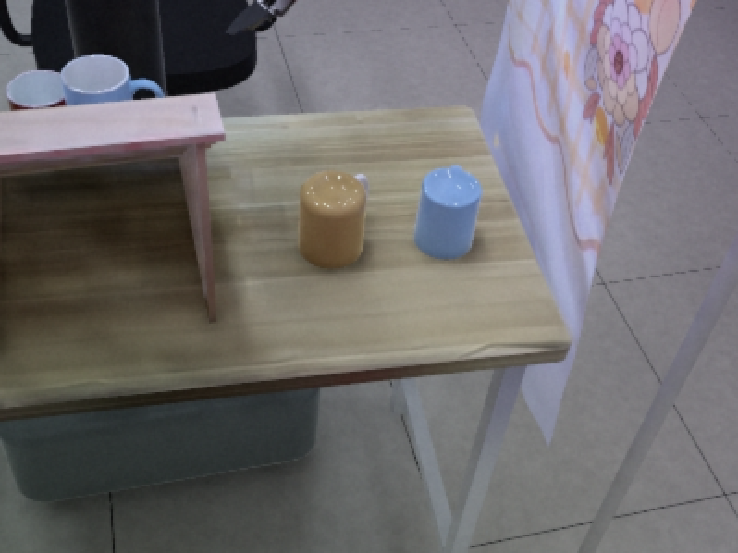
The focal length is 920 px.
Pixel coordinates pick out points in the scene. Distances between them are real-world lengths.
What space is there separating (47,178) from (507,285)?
64.3 cm

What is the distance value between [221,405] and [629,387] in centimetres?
94.0

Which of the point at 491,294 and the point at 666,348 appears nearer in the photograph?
the point at 491,294

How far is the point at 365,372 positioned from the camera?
107.4 centimetres

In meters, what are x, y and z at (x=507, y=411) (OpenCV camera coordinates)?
(0.188, 0.183, 1.242)

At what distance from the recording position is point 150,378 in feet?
3.413

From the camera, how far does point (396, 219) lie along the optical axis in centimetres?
125.6

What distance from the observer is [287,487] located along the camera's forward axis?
1799mm

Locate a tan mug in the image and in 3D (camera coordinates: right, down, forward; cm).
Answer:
(335, 219), at (-4.1, -7.0, 111.7)

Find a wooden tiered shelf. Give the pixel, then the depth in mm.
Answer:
(78, 134), 881 mm

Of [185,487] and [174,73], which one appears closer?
[185,487]

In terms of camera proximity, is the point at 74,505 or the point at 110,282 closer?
the point at 110,282

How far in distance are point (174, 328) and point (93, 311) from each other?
0.102 meters

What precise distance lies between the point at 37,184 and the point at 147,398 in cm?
39.7

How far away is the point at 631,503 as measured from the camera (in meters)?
1.831

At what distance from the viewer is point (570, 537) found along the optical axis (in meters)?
1.770

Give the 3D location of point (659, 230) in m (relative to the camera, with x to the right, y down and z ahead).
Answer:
(0.767, -0.122, 2.410)

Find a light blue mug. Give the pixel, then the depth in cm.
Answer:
(446,198), 115.0 cm

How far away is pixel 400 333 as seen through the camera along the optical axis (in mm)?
1114

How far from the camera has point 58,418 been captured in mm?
1575
